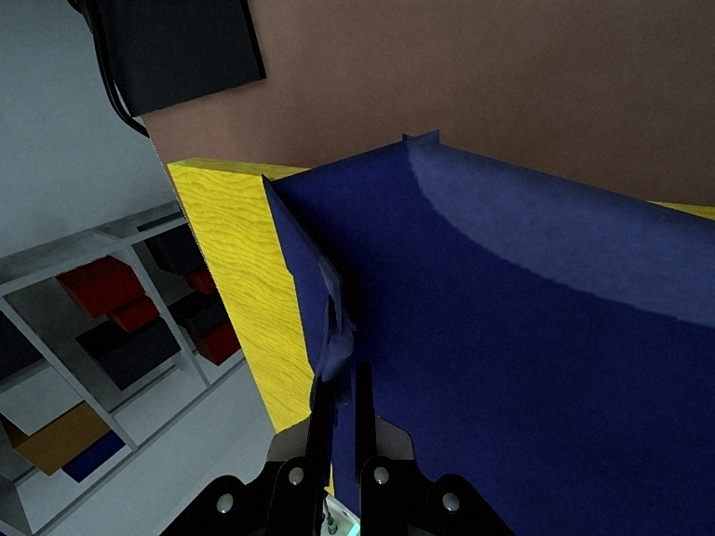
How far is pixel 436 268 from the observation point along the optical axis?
109 mm

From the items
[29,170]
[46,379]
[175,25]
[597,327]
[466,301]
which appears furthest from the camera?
[29,170]

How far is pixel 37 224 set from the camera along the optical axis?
135.6 cm

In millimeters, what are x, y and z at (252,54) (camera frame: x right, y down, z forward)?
(-72, -147, 202)

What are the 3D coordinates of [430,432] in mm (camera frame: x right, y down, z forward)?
(41, 92, 164)

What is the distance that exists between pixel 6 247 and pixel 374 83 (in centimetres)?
191.2

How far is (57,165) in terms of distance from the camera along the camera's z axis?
1371 mm

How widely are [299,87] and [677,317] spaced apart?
22.2cm

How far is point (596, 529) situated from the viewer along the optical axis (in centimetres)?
12.9

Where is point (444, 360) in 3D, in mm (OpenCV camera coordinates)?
(38, 41, 130)

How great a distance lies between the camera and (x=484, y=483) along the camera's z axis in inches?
6.27

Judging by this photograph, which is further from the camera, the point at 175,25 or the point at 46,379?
the point at 46,379

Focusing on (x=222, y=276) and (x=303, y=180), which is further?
(x=222, y=276)

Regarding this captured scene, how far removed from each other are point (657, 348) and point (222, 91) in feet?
0.999

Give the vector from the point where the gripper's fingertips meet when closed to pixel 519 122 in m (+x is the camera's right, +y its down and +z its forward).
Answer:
(0.084, -0.118, 0.015)

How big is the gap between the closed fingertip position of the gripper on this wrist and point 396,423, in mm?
78

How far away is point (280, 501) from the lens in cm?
7.8

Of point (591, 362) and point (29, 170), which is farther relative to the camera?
point (29, 170)

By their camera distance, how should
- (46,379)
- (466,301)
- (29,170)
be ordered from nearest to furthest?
(466,301)
(46,379)
(29,170)

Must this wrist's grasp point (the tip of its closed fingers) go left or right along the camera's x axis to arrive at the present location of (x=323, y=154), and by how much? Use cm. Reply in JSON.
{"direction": "left", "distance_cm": 2.0}

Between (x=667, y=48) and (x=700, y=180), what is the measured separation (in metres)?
0.053

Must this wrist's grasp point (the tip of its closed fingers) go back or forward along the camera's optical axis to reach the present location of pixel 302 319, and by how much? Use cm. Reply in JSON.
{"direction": "forward", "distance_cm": 4.7}

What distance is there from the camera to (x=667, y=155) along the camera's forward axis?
0.121 meters

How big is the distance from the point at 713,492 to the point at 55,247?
2.022 m

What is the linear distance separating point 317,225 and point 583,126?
126 millimetres

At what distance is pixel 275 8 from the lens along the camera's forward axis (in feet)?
0.602

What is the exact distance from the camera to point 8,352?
1.120 m
